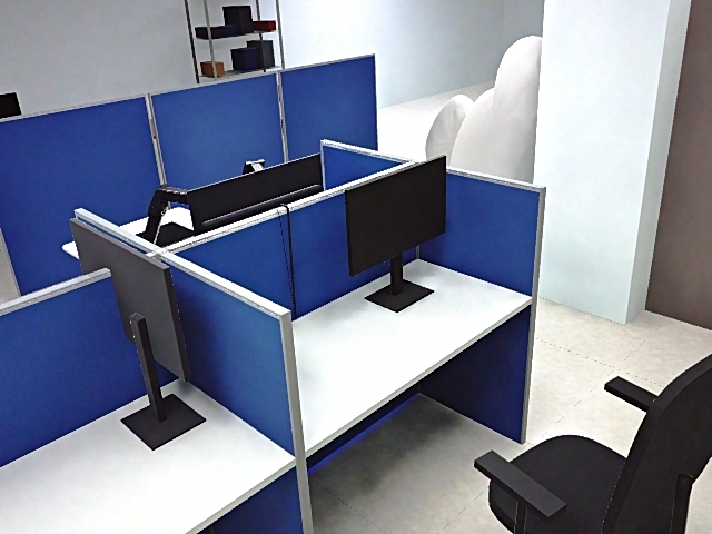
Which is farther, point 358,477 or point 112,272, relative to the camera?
point 358,477

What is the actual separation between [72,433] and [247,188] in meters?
1.008

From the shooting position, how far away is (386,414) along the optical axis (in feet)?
10.117

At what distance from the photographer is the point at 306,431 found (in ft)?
6.112

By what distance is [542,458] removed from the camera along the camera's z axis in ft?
6.828

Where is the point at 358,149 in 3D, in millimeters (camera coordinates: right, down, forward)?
(13, -545, 2971)

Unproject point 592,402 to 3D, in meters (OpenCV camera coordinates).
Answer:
(1.144, 0.654, 3.098)

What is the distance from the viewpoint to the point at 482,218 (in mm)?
2584

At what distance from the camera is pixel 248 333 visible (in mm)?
1720

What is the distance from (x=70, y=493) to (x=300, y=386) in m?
0.719

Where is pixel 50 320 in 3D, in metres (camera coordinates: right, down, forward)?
(-0.847, 0.150, 1.774)

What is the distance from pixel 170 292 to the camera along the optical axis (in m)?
1.620

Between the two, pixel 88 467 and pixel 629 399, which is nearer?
pixel 88 467

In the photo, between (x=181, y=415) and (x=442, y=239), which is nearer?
(x=181, y=415)

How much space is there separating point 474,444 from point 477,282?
2.485 ft

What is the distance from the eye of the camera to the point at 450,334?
2.312 metres

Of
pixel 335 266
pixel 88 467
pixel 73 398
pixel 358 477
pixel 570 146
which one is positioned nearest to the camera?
pixel 88 467

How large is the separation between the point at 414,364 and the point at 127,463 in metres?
0.936

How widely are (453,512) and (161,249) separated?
1515mm

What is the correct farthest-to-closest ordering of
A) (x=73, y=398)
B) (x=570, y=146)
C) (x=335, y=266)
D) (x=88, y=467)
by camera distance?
1. (x=570, y=146)
2. (x=335, y=266)
3. (x=73, y=398)
4. (x=88, y=467)

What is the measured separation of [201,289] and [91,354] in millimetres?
395

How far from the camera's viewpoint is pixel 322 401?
1.989m

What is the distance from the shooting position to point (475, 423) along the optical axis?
9.850 feet
